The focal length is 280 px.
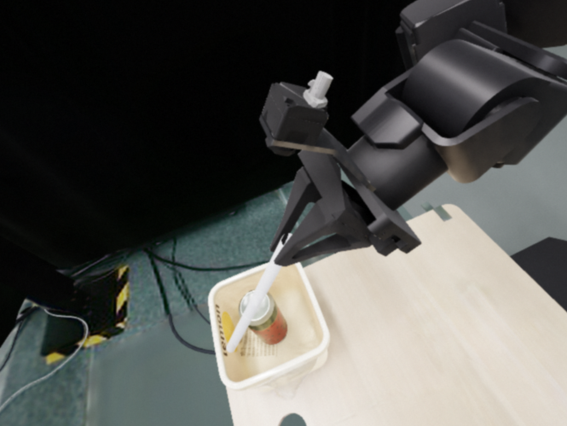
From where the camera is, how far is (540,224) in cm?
120.6

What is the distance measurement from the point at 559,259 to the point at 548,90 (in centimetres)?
108.3

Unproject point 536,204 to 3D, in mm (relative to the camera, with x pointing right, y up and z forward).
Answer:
(1200, 43, 1265)

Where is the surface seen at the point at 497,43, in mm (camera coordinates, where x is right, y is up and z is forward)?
(170, 135, 209)

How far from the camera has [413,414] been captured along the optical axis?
0.445 meters

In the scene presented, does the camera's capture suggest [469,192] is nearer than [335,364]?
No

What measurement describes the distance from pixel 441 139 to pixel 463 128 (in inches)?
0.56

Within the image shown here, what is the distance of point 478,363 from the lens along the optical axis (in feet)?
1.525

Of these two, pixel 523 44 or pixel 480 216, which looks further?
pixel 480 216

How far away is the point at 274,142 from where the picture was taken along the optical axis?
0.139m

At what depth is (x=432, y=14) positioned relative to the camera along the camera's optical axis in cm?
28.0

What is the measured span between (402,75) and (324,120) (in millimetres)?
93

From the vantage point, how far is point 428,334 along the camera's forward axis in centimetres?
50.3

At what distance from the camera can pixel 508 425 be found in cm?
41.5

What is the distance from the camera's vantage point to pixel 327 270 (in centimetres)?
60.9

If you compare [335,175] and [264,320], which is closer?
[335,175]

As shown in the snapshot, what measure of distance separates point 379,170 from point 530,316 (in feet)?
1.752
